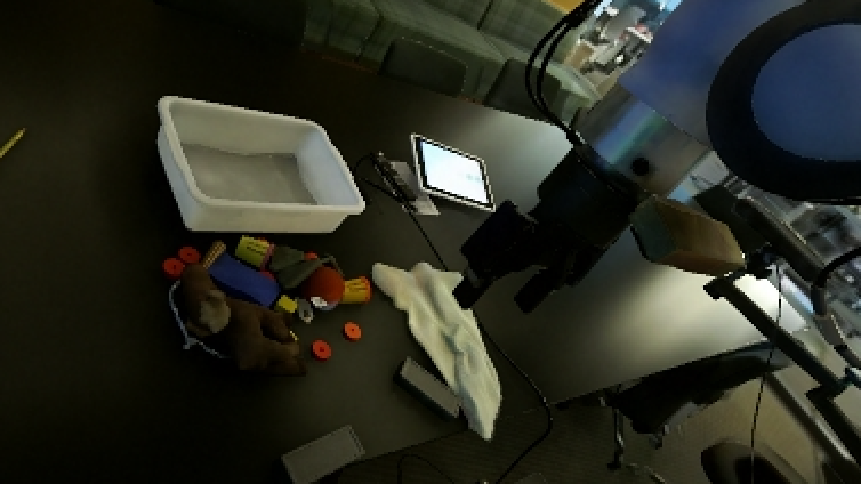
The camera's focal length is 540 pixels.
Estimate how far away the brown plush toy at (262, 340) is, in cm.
81.2
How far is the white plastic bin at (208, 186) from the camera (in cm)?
106.2
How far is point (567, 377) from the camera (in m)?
1.250
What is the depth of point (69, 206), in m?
0.834
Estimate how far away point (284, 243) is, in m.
1.040
